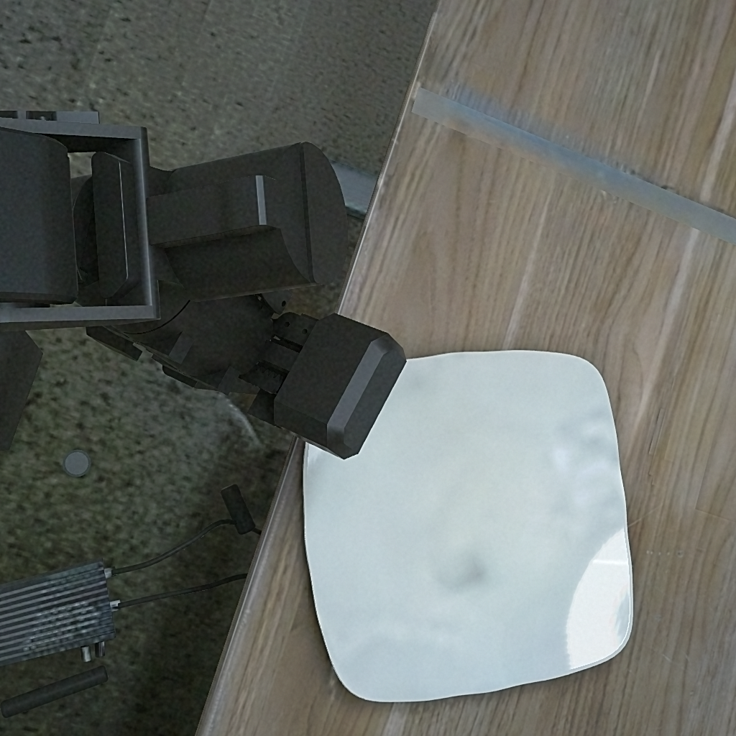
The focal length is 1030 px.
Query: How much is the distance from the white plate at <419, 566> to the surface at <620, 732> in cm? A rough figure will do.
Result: ~18 centimeters
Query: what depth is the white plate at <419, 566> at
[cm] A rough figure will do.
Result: ~65 centimeters
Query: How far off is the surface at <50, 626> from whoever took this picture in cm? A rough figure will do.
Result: ~107 centimeters
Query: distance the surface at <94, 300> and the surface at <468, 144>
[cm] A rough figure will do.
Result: ~33 centimeters
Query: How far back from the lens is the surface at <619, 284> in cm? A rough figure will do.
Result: ~70 centimeters
